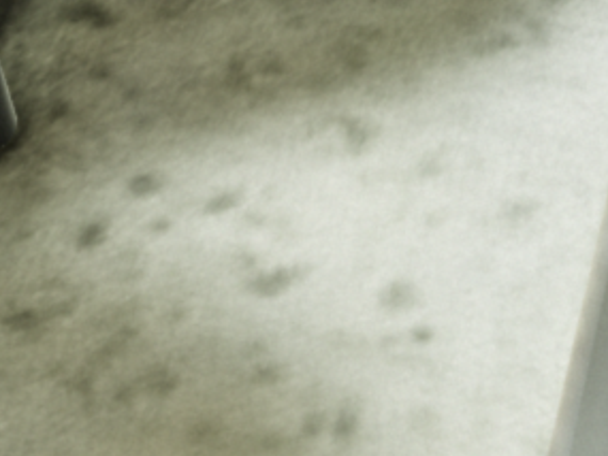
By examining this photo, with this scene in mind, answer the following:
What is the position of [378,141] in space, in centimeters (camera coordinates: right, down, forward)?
(1.4, -1.6, 26.3)

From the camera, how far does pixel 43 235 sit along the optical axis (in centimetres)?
25.5

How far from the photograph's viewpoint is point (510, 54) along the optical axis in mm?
278

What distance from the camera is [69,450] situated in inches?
8.58

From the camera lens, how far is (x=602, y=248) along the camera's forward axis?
0.245m

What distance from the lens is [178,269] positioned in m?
0.244

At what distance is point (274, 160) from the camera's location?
0.862 feet

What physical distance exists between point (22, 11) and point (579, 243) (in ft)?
0.468

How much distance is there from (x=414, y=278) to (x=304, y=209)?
0.027 m

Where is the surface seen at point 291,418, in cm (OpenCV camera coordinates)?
(-0.2, 2.9, 21.7)

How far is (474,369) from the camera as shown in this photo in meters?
0.219

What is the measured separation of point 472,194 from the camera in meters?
0.249

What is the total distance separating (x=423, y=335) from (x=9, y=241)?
3.14 inches

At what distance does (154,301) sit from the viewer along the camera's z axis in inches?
9.42

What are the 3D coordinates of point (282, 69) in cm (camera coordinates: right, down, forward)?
(-0.4, -3.3, 28.4)

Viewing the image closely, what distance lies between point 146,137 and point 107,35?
0.127 ft

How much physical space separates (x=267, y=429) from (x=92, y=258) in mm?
52
